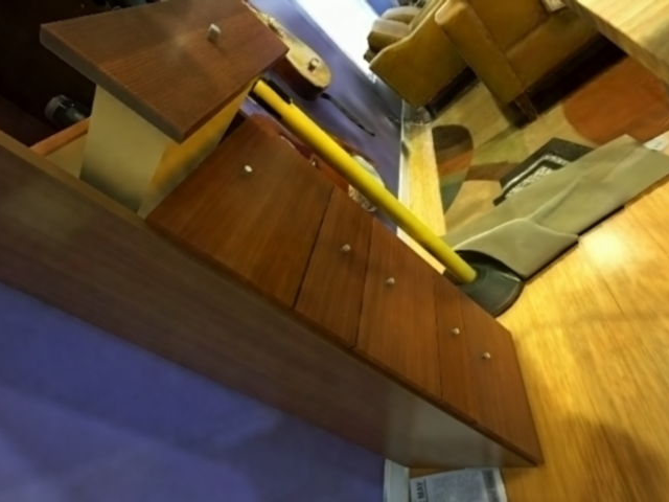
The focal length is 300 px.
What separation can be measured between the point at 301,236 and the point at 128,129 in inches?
11.34

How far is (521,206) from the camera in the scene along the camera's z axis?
116.1 cm

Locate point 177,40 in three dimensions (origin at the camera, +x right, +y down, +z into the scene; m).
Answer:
(-0.175, -0.234, 0.331)

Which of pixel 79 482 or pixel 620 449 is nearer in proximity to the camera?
pixel 79 482

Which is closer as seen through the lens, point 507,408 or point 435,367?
point 435,367

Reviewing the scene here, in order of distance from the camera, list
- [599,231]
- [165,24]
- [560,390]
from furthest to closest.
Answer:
1. [599,231]
2. [560,390]
3. [165,24]

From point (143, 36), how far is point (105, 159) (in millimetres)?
142

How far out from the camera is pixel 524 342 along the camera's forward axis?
90.4cm

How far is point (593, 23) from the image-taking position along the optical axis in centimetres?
31.9

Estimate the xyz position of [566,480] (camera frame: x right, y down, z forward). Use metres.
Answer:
(0.511, 0.507, 0.667)

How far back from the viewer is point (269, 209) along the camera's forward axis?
0.509 m

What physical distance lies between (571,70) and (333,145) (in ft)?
4.617

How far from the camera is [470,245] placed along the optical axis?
112.5 centimetres

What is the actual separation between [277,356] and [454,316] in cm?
46.0

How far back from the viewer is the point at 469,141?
1807mm

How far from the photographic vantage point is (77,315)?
586 millimetres

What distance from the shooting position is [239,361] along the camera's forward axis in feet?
1.955

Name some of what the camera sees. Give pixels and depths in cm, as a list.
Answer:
- folded rug (577, 200): 101.8 cm
- yellow stanchion post (480, 280): 109.3 cm
- wooden drawer (222, 217): 43.7 cm
